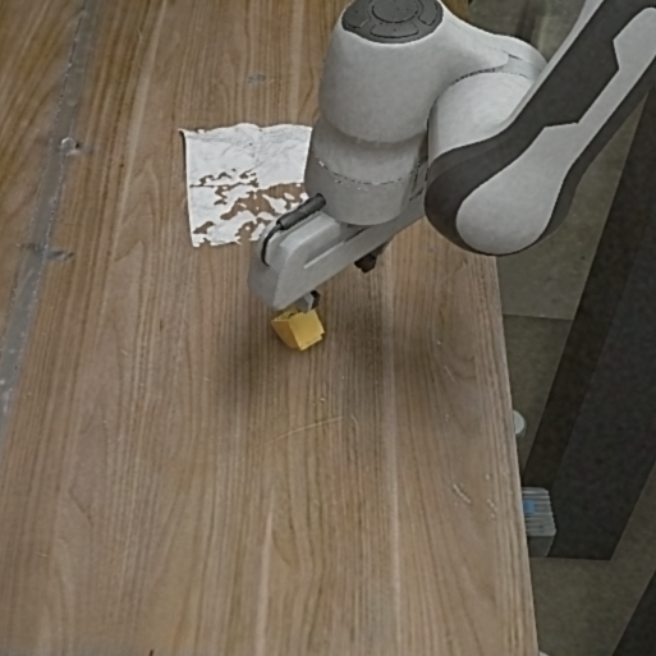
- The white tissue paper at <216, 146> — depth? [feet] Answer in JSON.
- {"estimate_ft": 4.4}
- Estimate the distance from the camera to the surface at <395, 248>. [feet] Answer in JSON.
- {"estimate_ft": 4.2}
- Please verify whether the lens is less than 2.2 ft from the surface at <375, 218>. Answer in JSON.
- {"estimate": false}
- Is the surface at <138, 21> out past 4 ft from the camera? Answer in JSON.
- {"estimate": true}
